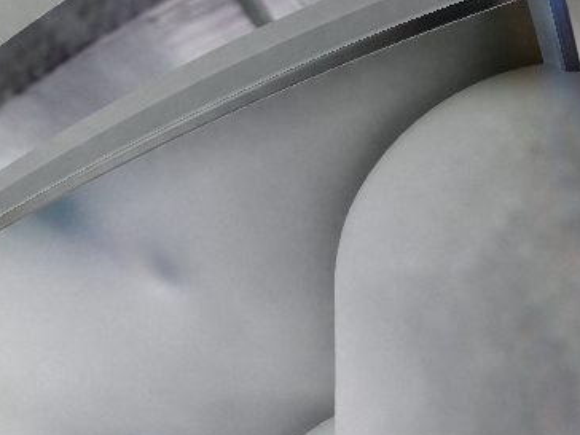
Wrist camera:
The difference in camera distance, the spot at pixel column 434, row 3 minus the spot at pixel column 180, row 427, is -0.109 m.
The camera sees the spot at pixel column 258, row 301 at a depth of 0.159 m.
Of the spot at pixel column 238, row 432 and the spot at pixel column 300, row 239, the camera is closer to the spot at pixel column 300, row 239.
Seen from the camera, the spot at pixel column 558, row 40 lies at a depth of 0.095 m.
